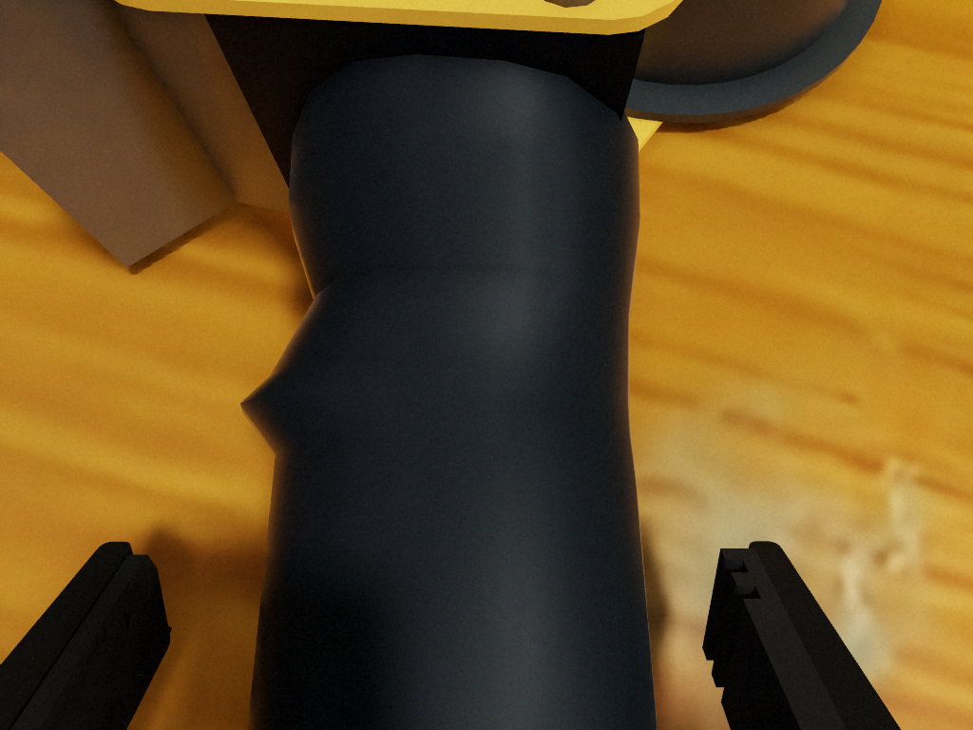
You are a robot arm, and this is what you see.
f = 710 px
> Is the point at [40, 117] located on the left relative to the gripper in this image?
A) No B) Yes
B)
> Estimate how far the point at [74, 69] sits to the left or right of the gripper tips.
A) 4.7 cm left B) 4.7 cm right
A)
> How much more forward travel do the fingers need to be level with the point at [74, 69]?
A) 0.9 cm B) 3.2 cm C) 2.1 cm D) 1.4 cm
B)
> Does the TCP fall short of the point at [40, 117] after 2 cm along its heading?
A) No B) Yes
B)
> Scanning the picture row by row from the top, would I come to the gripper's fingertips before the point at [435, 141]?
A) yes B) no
B)
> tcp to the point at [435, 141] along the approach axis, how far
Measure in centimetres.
0.5 cm
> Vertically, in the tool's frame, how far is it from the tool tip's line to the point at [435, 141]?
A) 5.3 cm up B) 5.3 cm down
A)
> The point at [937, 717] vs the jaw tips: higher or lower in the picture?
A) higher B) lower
B)
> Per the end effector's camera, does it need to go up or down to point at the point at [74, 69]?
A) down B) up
B)
